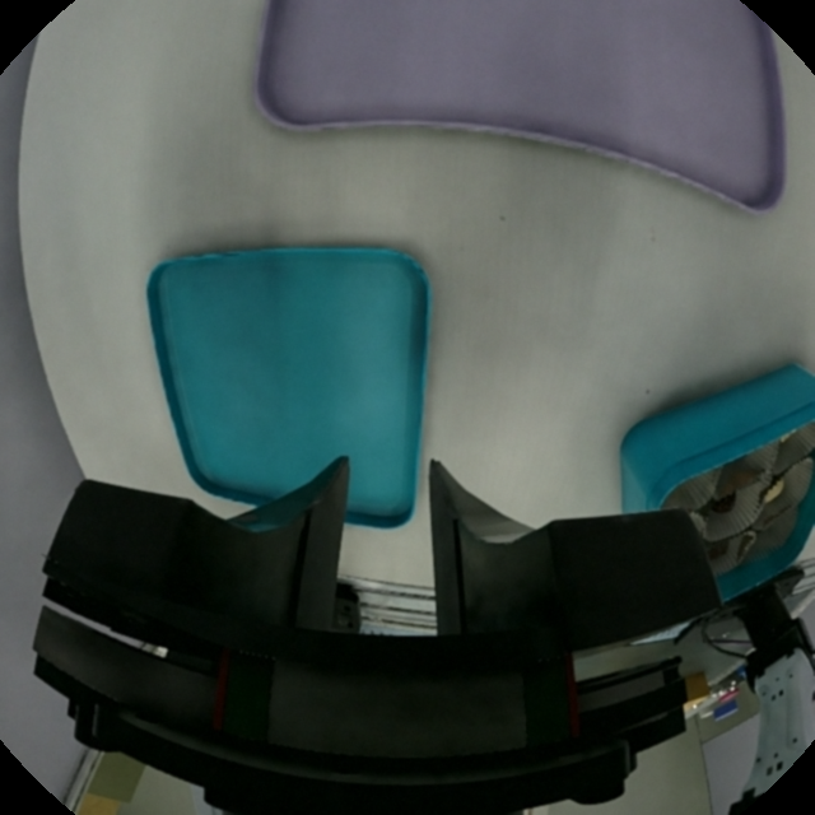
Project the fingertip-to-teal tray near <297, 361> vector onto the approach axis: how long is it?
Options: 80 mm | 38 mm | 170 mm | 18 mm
80 mm
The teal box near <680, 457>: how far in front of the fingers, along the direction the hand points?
5 mm
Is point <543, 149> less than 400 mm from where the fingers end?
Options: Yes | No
Yes
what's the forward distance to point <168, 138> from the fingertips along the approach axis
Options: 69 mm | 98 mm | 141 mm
141 mm
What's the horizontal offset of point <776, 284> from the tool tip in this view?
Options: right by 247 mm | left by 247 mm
right by 247 mm
